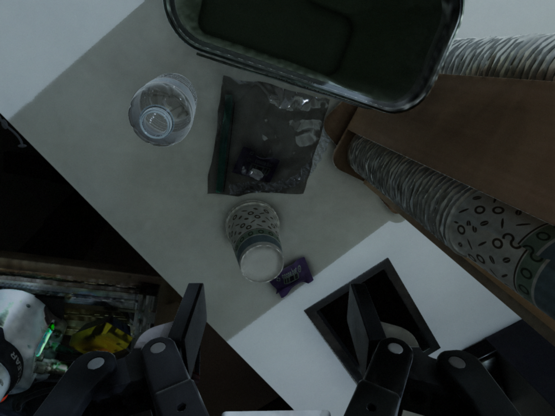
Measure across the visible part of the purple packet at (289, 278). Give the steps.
Real size: about 6.9 cm
Opposite edges: (274, 287), (308, 268)
Size in pixels = sqrt((308 - 274)^2 + (287 - 268)^2) = 39 px
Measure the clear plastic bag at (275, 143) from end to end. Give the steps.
Real size: about 17.1 cm
Opposite edges: (216, 134), (326, 151)
Size in pixels = sqrt((326 - 216)^2 + (151 - 134)^2) = 111 px
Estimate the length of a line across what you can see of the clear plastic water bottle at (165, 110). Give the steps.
Real size: about 6.4 cm
Opposite edges: (148, 82), (182, 139)
Size in pixels = sqrt((182 - 148)^2 + (139 - 82)^2) = 66 px
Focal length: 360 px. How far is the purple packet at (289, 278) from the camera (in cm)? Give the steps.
Distance from the camera = focal length * real size / size in pixels = 360 * 6.9 / 39 = 63.7 cm
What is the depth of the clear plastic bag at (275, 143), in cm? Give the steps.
Distance from the camera = focal length * real size / size in pixels = 360 * 17.1 / 111 = 55.5 cm
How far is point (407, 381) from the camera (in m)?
0.122
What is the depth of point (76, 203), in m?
1.047
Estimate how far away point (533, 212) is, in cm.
23.3
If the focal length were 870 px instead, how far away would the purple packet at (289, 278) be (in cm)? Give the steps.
Distance from the camera = focal length * real size / size in pixels = 870 * 6.9 / 39 = 153.9 cm
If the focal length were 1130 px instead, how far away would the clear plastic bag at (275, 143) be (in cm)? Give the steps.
Distance from the camera = focal length * real size / size in pixels = 1130 * 17.1 / 111 = 174.1 cm
